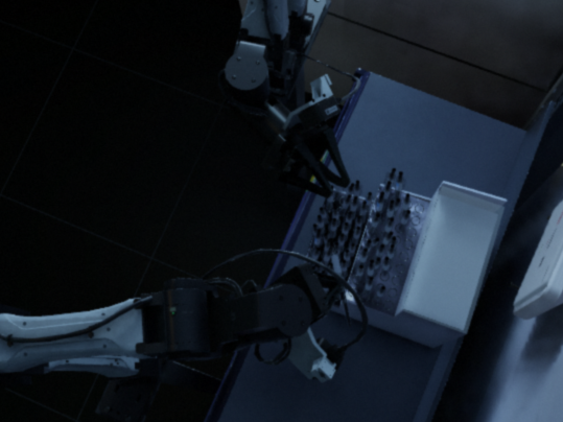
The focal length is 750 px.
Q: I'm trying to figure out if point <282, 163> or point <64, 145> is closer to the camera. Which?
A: Point <282, 163> is in front.
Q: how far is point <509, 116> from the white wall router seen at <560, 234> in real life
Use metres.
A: Estimated: 1.4 metres.
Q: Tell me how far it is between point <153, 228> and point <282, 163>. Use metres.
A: They're about 1.6 metres apart.
